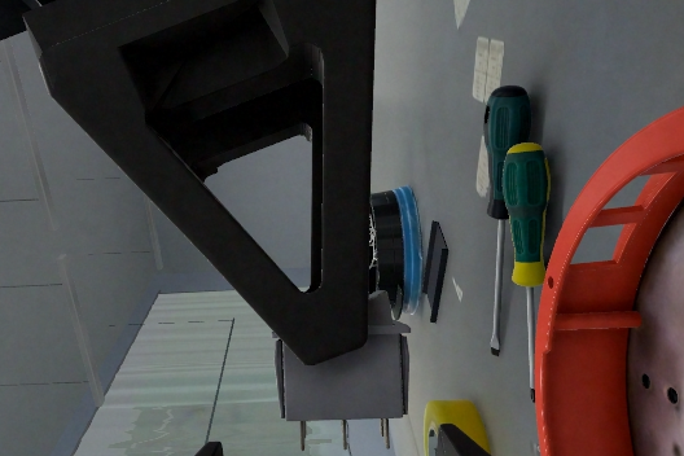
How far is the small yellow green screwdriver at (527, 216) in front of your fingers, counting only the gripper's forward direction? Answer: 27.5 cm from the fingertips.
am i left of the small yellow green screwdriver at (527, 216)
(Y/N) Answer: Y
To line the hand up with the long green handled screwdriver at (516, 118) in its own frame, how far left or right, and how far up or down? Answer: The sideways and vertical offset from the gripper's axis to the long green handled screwdriver at (516, 118) is 15.2 cm to the right and 2.3 cm up.
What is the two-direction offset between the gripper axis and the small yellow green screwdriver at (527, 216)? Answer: Move the gripper 15.3 cm to the right and 4.0 cm down.
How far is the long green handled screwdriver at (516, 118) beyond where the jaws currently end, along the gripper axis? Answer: About 32.2 cm along the axis.
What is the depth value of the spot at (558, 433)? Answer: It's about 24.4 cm away.
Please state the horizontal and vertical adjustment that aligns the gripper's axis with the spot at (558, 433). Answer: The in-plane displacement from the gripper axis to the spot at (558, 433) amounts to 11.3 cm to the right and 8.9 cm down.
